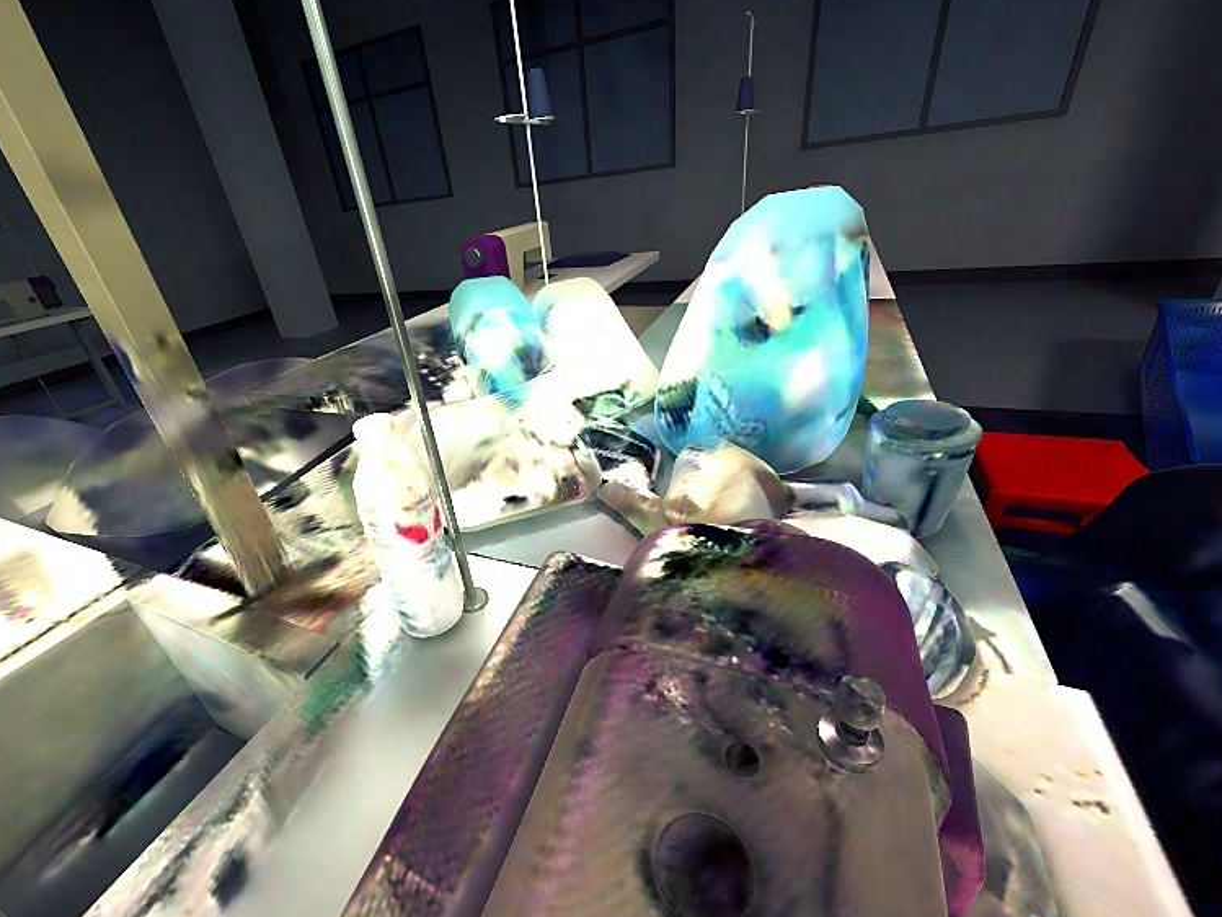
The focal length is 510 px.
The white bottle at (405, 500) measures 63 mm across.
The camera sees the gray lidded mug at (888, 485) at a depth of 499 mm.
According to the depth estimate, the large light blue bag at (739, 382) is 576 mm from the camera.
